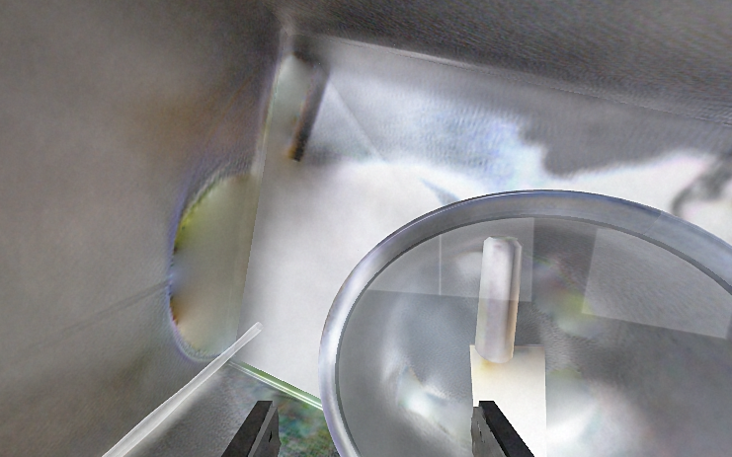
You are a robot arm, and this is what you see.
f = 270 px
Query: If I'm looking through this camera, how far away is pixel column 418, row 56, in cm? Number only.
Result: 22.5
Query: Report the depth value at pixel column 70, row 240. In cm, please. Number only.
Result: 15.5
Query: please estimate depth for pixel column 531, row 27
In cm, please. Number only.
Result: 16.0
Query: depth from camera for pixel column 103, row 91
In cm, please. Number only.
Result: 14.8
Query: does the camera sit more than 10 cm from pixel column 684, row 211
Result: Yes.
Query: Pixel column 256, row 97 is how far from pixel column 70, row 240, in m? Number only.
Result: 0.180
